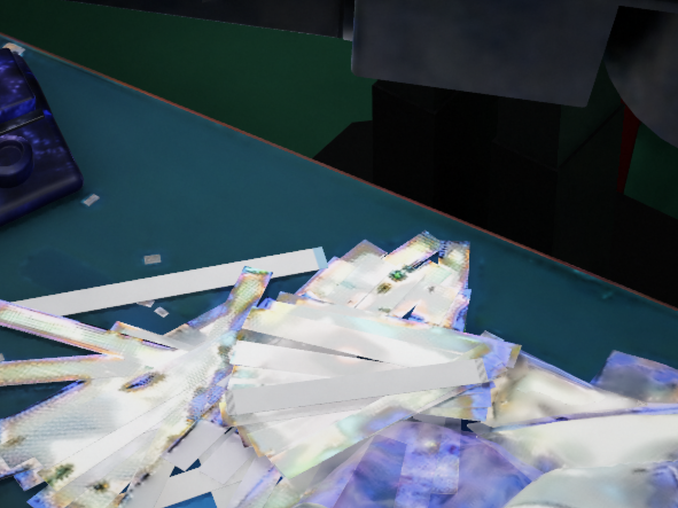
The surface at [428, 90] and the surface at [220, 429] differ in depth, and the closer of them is the surface at [220, 429].
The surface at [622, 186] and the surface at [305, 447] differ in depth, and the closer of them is the surface at [305, 447].
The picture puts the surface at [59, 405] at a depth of 94.5 cm.
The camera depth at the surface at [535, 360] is 95.7 cm.
